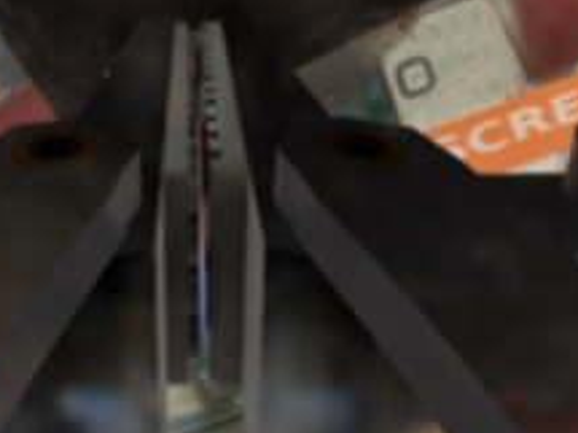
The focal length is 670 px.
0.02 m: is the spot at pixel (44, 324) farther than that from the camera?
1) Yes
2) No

1) Yes

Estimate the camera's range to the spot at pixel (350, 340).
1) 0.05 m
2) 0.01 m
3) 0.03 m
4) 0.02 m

1) 0.05 m

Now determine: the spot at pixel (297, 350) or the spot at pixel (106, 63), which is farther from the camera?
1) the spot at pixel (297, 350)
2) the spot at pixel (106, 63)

2) the spot at pixel (106, 63)

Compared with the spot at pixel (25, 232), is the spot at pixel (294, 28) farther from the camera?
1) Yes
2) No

1) Yes

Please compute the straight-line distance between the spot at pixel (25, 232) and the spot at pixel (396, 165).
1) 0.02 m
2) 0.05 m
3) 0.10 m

1) 0.02 m

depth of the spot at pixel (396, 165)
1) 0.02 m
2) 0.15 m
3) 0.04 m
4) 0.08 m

3) 0.04 m

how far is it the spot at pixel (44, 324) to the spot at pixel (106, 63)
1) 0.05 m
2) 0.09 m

2) 0.09 m

